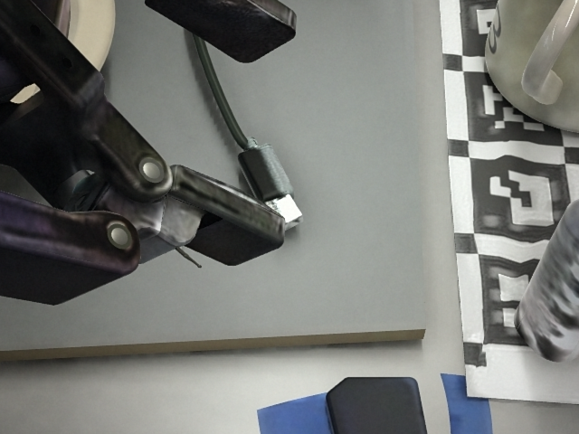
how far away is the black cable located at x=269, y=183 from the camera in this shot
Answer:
40.9 cm
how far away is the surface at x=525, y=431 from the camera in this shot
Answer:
37.9 cm
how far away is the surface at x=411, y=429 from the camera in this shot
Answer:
36.8 cm
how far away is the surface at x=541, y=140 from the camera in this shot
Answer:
45.6 cm
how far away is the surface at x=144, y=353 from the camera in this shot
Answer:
38.4 cm
